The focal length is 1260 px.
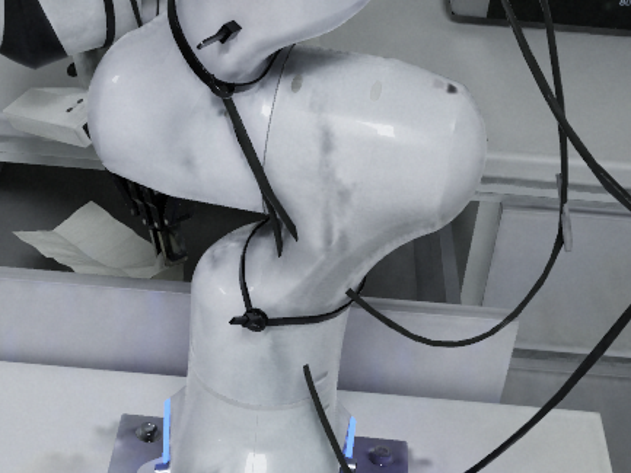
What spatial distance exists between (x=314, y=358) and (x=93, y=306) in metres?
0.318

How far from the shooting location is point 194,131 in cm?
75.0

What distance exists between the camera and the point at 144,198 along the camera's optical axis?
112.6 cm

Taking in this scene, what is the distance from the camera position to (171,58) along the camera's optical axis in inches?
28.93

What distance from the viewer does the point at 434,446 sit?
109.1 cm

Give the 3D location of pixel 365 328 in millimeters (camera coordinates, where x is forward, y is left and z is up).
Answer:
(1116, -44, -81)

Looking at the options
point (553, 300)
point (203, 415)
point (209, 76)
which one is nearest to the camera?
point (209, 76)

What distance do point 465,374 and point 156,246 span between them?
306mm

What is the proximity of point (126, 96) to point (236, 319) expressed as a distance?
154 mm

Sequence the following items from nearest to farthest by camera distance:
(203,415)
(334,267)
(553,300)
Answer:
(334,267) → (203,415) → (553,300)

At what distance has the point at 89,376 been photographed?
1129 millimetres

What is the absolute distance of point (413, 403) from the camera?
1133 mm

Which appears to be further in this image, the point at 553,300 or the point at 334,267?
the point at 553,300

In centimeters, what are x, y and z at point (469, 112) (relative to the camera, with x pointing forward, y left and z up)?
(76.3, -9.3, 7.4)

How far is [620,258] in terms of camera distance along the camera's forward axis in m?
1.286

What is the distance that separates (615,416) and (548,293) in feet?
0.645

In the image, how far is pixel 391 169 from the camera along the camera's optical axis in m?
0.747

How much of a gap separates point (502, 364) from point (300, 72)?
0.469 m

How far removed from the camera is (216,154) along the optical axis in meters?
0.759

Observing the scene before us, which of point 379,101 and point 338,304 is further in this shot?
point 338,304

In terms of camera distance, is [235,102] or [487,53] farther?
[487,53]

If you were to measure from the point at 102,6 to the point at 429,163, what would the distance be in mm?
323

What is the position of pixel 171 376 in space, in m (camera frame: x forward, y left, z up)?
(1.138, 0.132, -0.128)
